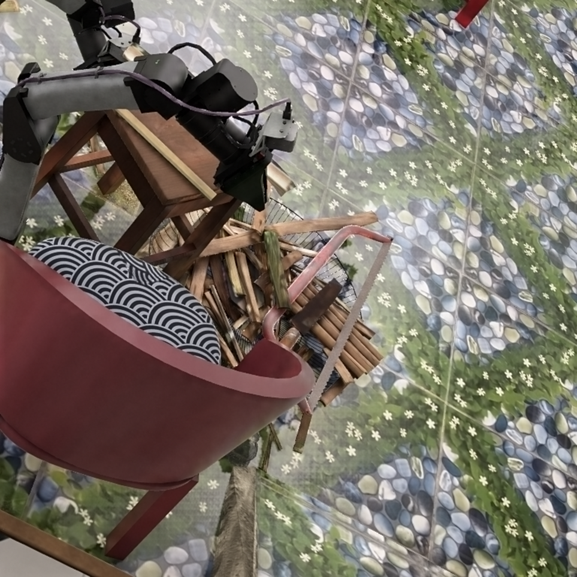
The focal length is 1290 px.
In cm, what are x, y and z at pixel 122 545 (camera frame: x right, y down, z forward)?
(-27.1, 41.9, 210.0)

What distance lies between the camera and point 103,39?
254.7cm

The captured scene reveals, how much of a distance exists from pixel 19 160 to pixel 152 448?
53.2 centimetres

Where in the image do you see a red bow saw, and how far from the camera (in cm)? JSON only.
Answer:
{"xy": [340, 342], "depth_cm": 260.5}

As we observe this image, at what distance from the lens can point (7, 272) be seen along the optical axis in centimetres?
174.3

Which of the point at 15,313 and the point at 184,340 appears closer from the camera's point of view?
the point at 15,313

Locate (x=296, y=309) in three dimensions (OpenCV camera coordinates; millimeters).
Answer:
(16, 42, 2609)

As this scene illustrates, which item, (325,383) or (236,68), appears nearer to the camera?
(236,68)

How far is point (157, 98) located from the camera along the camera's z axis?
1.857 m

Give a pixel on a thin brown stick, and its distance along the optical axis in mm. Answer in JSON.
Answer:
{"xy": [216, 297], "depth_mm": 2531}

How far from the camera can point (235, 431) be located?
173.9 cm

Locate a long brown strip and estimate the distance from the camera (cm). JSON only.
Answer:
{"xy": [285, 230], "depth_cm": 269.2}

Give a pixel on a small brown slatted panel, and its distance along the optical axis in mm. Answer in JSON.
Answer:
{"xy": [353, 362], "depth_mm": 2590}

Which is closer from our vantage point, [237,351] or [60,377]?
[60,377]

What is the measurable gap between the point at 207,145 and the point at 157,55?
149 mm

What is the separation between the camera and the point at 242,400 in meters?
1.638

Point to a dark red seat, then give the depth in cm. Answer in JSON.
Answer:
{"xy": [80, 389], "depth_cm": 167.0}

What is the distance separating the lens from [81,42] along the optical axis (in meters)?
2.540

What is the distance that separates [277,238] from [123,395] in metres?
1.052

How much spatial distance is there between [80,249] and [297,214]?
2.905 feet

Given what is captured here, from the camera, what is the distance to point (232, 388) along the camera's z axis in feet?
5.293

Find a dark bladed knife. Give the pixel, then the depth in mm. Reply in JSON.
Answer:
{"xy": [332, 292], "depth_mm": 2660}

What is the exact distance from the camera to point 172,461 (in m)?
1.803
